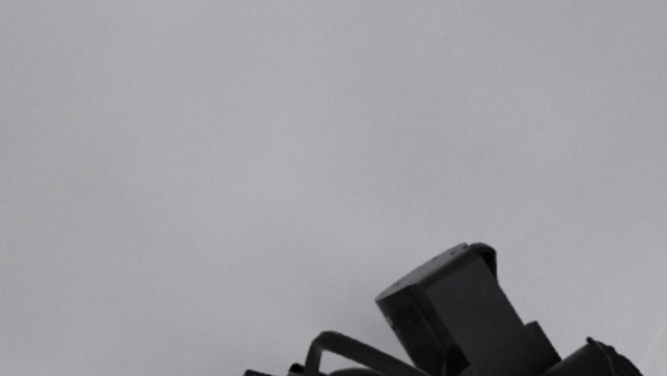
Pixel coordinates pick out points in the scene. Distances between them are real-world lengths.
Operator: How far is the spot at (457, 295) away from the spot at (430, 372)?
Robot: 0.05 meters
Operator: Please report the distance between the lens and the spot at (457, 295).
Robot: 1.27 meters
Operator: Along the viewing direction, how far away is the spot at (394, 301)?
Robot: 1.29 meters
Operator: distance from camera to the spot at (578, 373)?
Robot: 1.23 meters
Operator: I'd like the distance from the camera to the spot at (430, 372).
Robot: 1.30 meters
